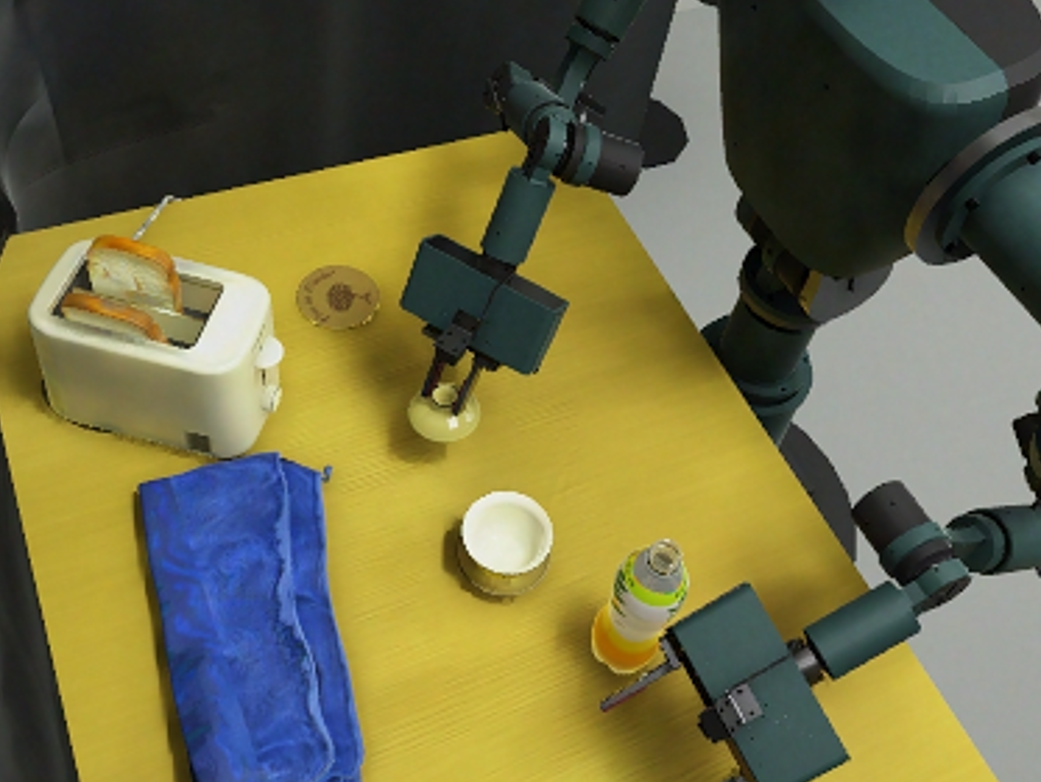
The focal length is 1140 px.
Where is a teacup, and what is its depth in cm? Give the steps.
Pixel: (495, 532)
Opposite edges: (463, 534), (552, 534)
Span in the image = 552 − 463 = 89 px
Actual span ≈ 8.8 cm
Depth = focal length × actual span / span in the image = 1140 × 8.8 / 89 = 112.7 cm
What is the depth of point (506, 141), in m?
1.568
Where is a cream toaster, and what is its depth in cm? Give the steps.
Pixel: (213, 395)
Opposite edges: (28, 315), (278, 378)
Span in the image = √((278 − 28)² + (378 − 315)²) = 258 px
Actual span ≈ 25.2 cm
Depth = focal length × actual span / span in the image = 1140 × 25.2 / 258 = 111.3 cm
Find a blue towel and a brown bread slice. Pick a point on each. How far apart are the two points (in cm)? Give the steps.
Blue towel: at (244, 643), depth ≈ 103.5 cm
Brown bread slice: at (138, 325), depth ≈ 104.6 cm
Offset in the image plane ≈ 30.6 cm
Depth offset = 104.6 − 103.5 = 1.1 cm
Total distance = √(offset in the image plane² + depth offset²) = √(30.6² + 1.1²) = 30.6 cm
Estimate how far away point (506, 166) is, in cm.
153.6
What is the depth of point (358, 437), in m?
1.236
